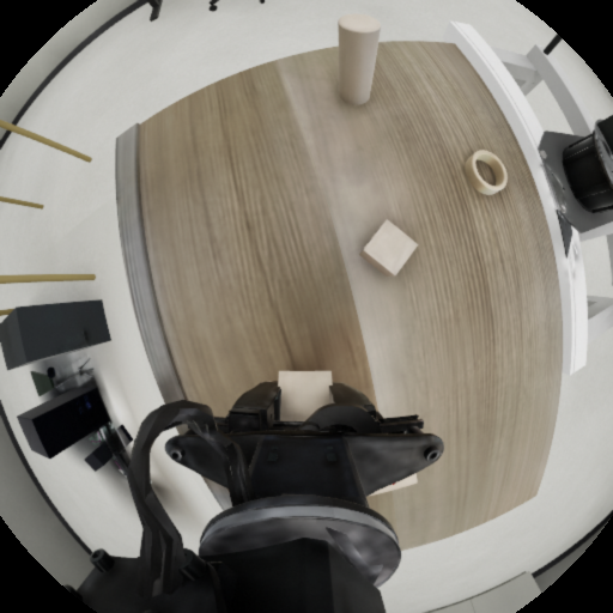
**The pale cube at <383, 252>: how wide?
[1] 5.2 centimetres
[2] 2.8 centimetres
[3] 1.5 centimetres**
[2]

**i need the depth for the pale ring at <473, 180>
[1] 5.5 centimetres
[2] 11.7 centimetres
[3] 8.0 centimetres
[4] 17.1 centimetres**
[4]

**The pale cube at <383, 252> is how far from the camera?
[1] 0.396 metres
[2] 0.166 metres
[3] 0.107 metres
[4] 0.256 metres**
[2]

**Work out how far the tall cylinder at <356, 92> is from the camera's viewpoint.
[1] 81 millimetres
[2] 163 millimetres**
[2]

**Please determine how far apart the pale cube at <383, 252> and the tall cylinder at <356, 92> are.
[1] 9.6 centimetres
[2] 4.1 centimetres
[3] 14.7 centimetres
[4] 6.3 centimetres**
[3]

